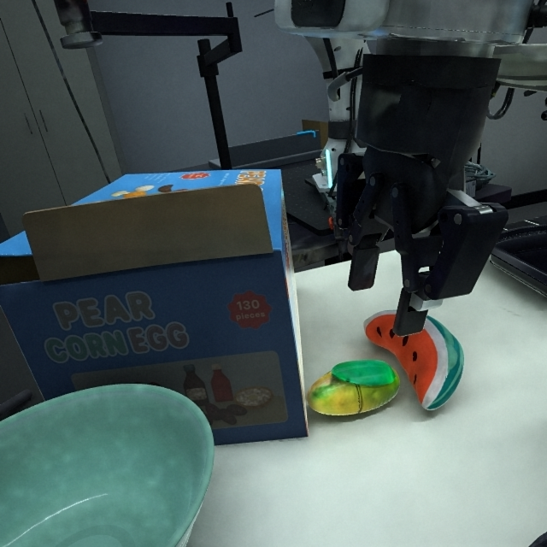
farther from camera: the surface at (430, 53) than the toy watermelon slice at (438, 373)? Reply YES or NO. NO
Distance from camera to the surface at (246, 167) minus distance to the surface at (35, 321): what is it? Tell me briefly. 1110 millimeters more distance.
Please tell me the depth of the surface at (466, 383) as seen from the camera. Tell me briefly. The surface at (466, 383) sits about 355 millimeters away.
Could you check if the green yellow toy food at (345, 383) is closer to the camera than 700 millimeters? Reply YES or NO. YES
